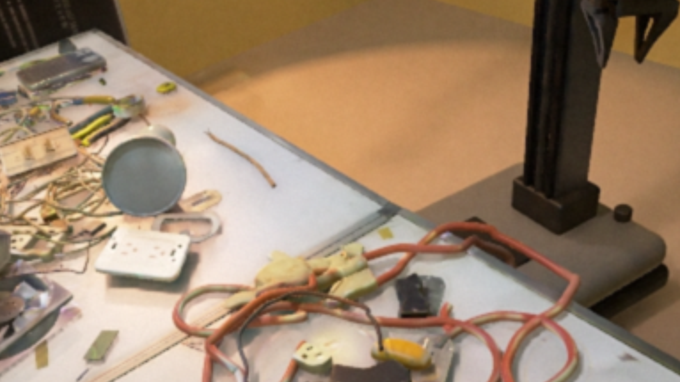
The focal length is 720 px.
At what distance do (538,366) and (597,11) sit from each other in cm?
41.8

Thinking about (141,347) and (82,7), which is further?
(82,7)

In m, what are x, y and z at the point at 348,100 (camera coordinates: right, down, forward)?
(0.031, -0.347, 2.798)

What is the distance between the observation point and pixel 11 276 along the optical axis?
83.0 cm

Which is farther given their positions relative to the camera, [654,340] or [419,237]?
[654,340]

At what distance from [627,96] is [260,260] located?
2092 mm

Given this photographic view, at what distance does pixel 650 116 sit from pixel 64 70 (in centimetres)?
191.9

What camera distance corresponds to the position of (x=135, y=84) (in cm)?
132.5

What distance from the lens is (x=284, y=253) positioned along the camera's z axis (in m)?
0.85

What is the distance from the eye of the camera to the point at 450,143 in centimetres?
246.6

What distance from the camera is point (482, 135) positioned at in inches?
97.74

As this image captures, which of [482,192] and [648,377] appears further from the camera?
[482,192]

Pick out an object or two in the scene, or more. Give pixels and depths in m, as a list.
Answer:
- black electrical connector (423, 294): 0.777 m

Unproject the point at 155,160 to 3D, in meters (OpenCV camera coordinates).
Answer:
(-0.244, -0.040, 0.937)

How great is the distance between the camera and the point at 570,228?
1706 mm

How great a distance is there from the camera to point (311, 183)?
0.99 m

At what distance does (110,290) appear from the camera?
2.766ft

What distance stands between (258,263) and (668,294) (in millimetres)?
1301
